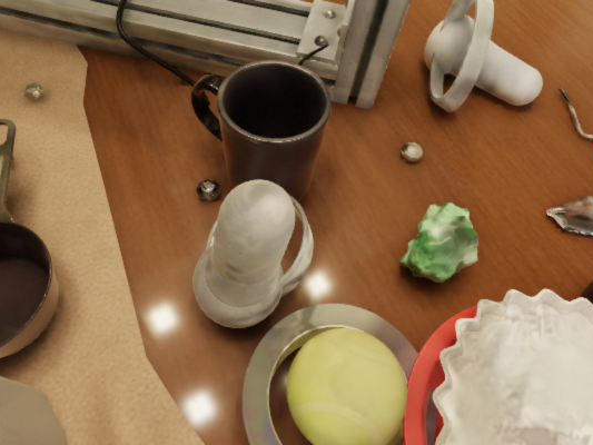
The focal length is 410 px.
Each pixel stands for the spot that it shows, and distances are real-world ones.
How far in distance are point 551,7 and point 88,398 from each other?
0.60 meters

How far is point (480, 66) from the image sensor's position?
0.34 m

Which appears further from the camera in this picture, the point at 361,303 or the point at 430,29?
the point at 430,29

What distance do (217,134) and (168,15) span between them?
0.15m

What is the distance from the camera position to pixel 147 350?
262 mm

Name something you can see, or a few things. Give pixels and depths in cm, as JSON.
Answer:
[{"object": "tennis ball", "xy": [354, 409], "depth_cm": 19.7}, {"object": "white rounded cylinder", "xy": [237, 269], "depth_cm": 20.2}, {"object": "dark mug", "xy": [268, 125], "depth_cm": 32.6}]

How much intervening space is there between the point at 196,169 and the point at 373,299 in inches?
6.77

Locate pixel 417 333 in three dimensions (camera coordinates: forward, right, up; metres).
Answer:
(0.285, 0.083, -0.076)

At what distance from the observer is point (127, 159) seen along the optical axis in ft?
1.09

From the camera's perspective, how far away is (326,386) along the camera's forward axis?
0.664 feet

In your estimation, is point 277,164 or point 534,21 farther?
point 534,21

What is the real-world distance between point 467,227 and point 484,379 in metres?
0.10

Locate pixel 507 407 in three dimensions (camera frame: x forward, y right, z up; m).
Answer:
(0.213, 0.107, -0.094)

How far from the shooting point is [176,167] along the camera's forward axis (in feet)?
1.09

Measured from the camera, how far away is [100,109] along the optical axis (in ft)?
1.16

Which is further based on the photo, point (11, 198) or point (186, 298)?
point (11, 198)

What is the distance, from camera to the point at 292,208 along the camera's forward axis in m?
0.19

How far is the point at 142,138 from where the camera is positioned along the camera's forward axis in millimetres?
344
